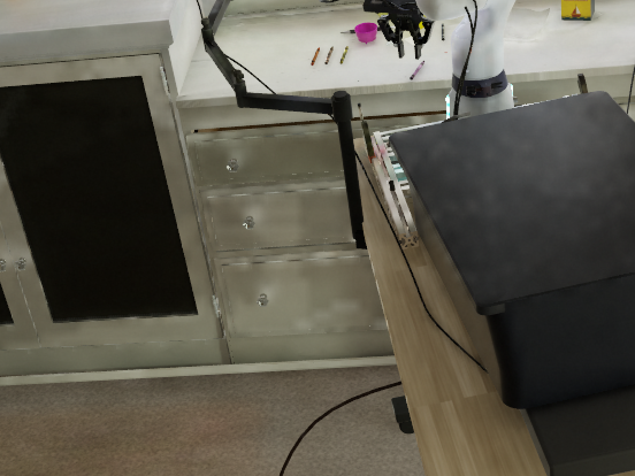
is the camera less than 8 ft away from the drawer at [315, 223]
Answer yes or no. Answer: No.
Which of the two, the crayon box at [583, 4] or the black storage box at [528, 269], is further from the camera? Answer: The crayon box.
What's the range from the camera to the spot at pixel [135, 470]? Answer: 11.4 ft.
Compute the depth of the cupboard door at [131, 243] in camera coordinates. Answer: 11.7 ft.
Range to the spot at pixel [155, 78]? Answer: 10.7 ft.
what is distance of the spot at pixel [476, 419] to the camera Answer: 7.5 ft.
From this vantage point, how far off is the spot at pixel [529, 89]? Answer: 10.5 ft.
